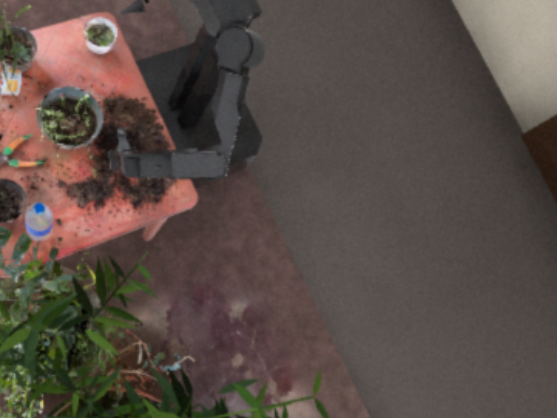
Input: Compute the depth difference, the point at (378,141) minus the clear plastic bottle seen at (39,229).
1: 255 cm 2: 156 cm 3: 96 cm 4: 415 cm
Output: 2: 156 cm
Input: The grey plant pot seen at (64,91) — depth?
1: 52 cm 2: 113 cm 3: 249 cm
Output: 3: 249 cm
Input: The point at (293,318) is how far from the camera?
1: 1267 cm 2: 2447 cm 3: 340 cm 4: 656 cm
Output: 3: 340 cm
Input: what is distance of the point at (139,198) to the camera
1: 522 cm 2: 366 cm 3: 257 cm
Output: 3: 257 cm
